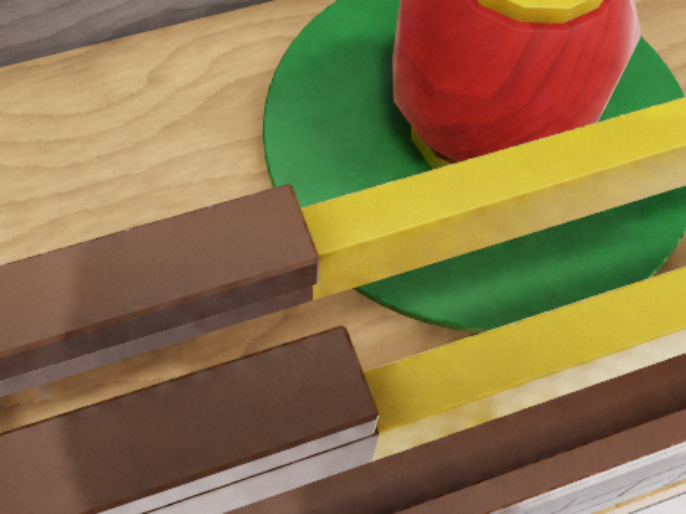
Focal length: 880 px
**I want to know how far the spot at (460, 229) is from the camera.**
about 6.8 centimetres

**What depth would a depth sensor at the camera report for the lantern at pixel (555, 9)?**
about 10.5 centimetres

**closest to cam between the spot at (478, 176) and the spot at (66, 91)?**
the spot at (478, 176)

**what is distance of the spot at (651, 458) to the camera**
about 12.9 centimetres

**how far away is the lantern at pixel (555, 9) from the spot at (347, 72)**
about 5.0 centimetres

**Under 20 centimetres from the camera, the spot at (503, 245)?**
yes

